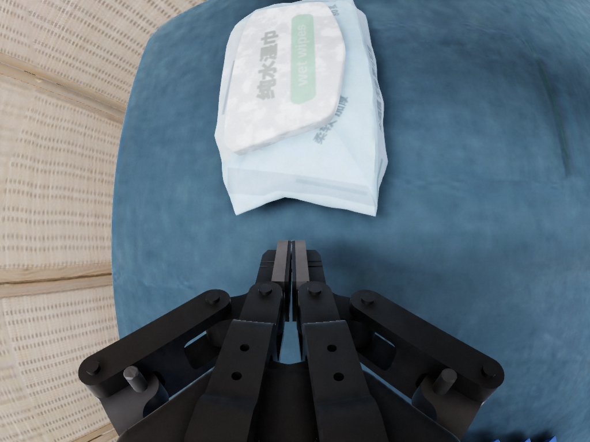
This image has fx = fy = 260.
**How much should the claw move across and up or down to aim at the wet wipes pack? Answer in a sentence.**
Getting the TCP in line with the wet wipes pack takes 0.3 centimetres to the right and 6.8 centimetres up.

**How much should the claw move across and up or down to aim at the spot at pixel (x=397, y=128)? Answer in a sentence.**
Getting the TCP in line with the spot at pixel (x=397, y=128) takes 7.5 centimetres to the right and 6.5 centimetres up.

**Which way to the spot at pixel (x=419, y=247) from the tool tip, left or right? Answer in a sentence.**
Aligning the TCP with the spot at pixel (x=419, y=247) requires a shift to the right.

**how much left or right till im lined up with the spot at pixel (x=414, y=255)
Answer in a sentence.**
The TCP must translate sideways to align with the spot at pixel (x=414, y=255), by 8.1 centimetres to the right.

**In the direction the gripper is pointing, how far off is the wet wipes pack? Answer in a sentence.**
Moving straight along its axis, the tool tip reaches the level of the wet wipes pack after 4.2 centimetres.

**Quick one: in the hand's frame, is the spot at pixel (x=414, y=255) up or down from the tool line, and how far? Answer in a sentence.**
In the gripper frame, the vertical correction needed to align with the spot at pixel (x=414, y=255) is 1.4 centimetres down.

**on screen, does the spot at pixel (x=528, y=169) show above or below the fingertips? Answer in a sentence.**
In the frame, the spot at pixel (x=528, y=169) is above the fingertips.

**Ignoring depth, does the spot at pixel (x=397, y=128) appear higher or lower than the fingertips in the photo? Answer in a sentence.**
The spot at pixel (x=397, y=128) is higher in the photo.

